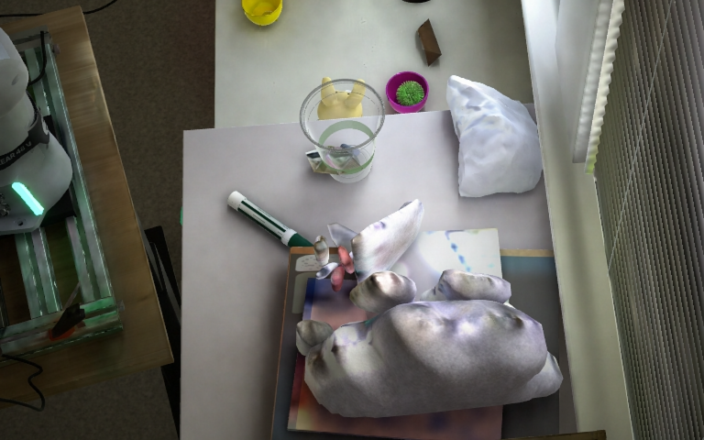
[request] Which has the larger distance to the camera, the brown angular block at (x=431, y=46) or the clear cup at (x=355, y=115)?
[reply] the brown angular block
[request] What's the distance to pixel (x=159, y=278) from the camera position, in m?
[reply] 2.19 m
[request] Pixel (x=509, y=29) vs pixel (x=436, y=223): is the first one nearer the camera?
[reply] no
